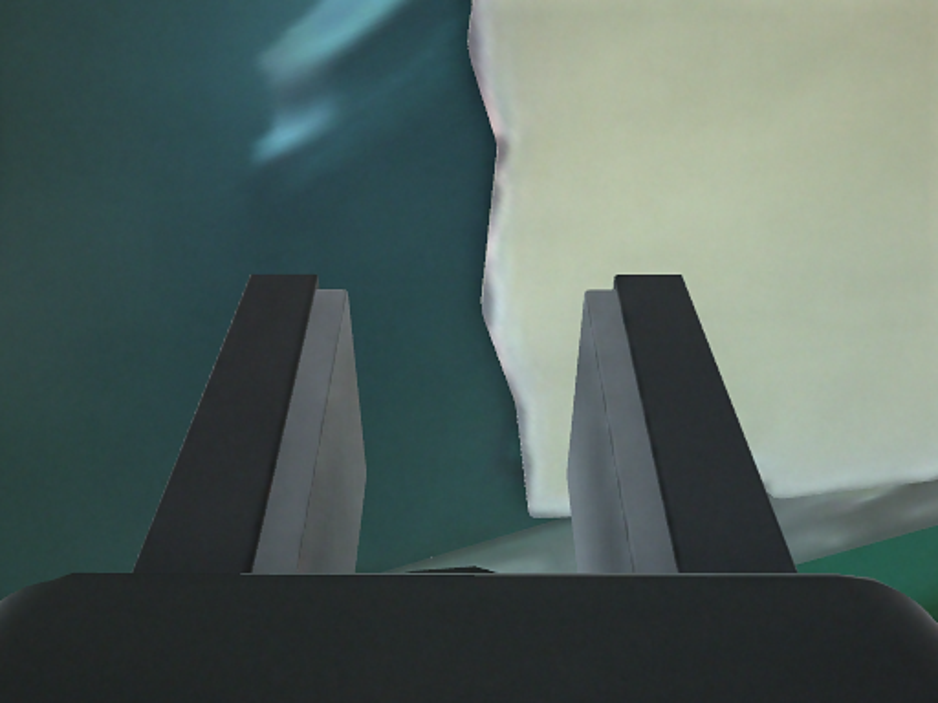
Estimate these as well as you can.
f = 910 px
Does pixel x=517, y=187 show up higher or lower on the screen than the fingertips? higher
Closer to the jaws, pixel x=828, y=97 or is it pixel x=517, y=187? pixel x=517, y=187
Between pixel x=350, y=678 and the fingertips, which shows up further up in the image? the fingertips
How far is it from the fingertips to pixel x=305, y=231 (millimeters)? 58 mm
